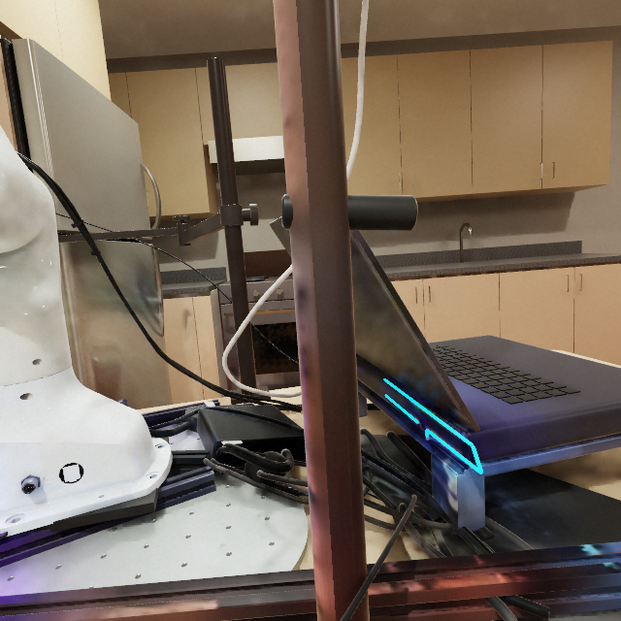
1. the depth at pixel (x=273, y=439)?
55.3 cm.
2. Give the depth of the laptop at (x=494, y=394) relative to the camera.
47.9 cm.
3. Distance between the laptop at (x=494, y=394) and pixel (x=273, y=439) please
28.2 cm.
4. I'd like the distance from the camera to pixel (x=63, y=510).
42.6 cm.
5. Which is the more faraway one, pixel (x=568, y=537) or pixel (x=498, y=402)?
Pixel (x=498, y=402).
6. What's the distance to pixel (x=533, y=523) from the camera position?
41.3 cm.
7. What distance separates pixel (x=28, y=315) from the camera?
43.6 cm.
8. Pixel (x=23, y=297) — depth?
44.1 cm.
